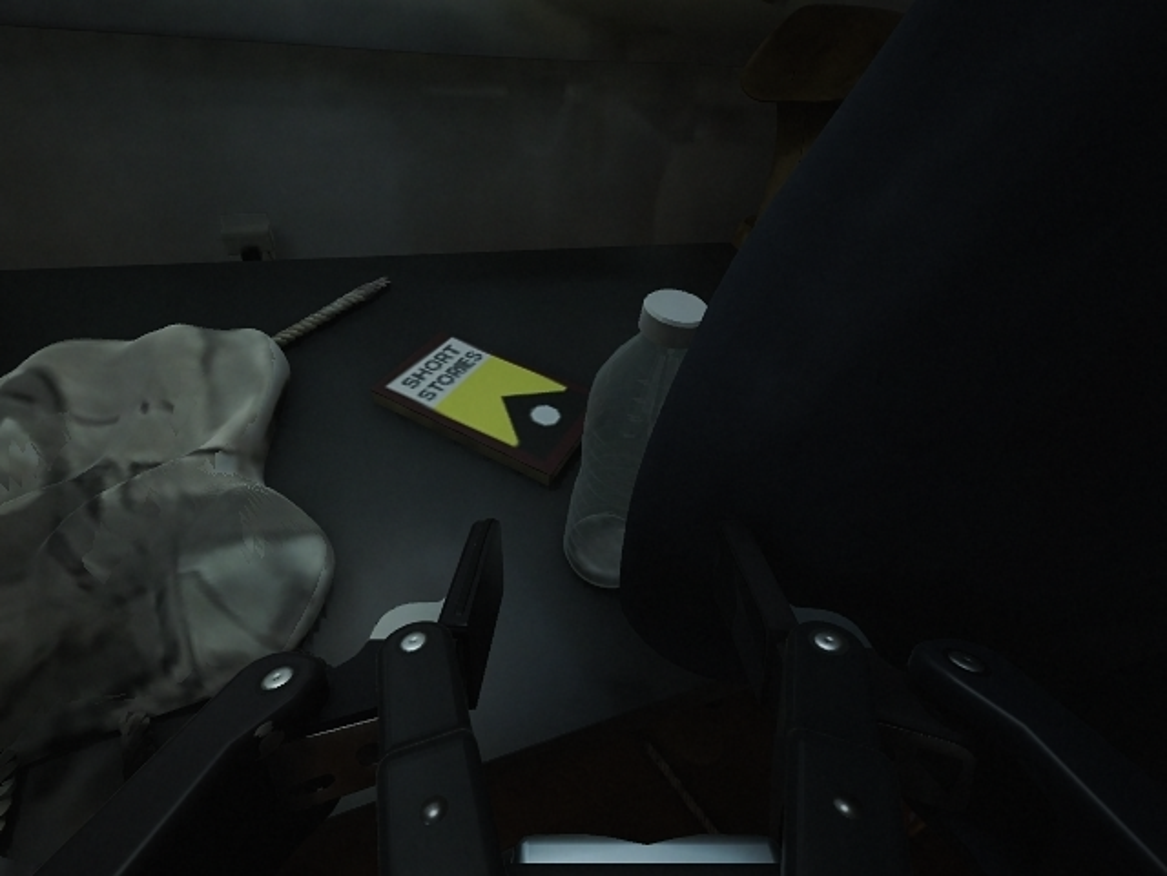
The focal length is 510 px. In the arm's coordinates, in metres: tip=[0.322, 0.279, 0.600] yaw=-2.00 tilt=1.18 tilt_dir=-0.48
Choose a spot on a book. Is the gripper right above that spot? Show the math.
Book: pixel (454, 378)
Going straight down, the gripper lands at: (517, 858)
Error right in the picture ≈ -0.097 m
Error up in the picture ≈ 0.282 m
Picture right, in the arm's axes = (cos(yaw), sin(yaw)) = (cos(-2.00), sin(-2.00)) = (-0.416, -0.909)
Picture up, in the arm's axes = (-sin(yaw), cos(yaw)) = (0.909, -0.416)
Move = error right × picture right + error up × picture up = -0.097 × (-0.416, -0.909) + 0.282 × (0.909, -0.416) = (0.297, -0.029) m
New position = tip + move = (0.322, 0.279) + (0.297, -0.029) = (0.619, 0.250) m
Length of the move = √(0.297² + (-0.029)²) = 0.298 m
Lined up (within 0.02 m)? 0.298 ≥ 0.02, so no
